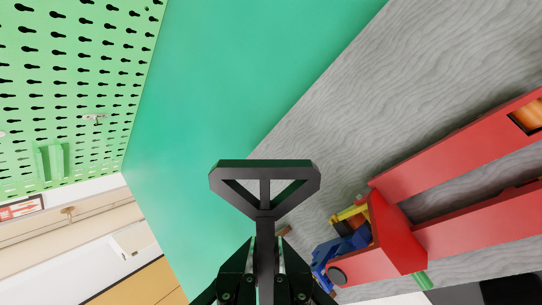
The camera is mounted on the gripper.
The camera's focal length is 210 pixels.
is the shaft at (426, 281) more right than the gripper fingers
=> Yes
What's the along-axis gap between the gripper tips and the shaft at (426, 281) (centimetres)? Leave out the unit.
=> 6.2
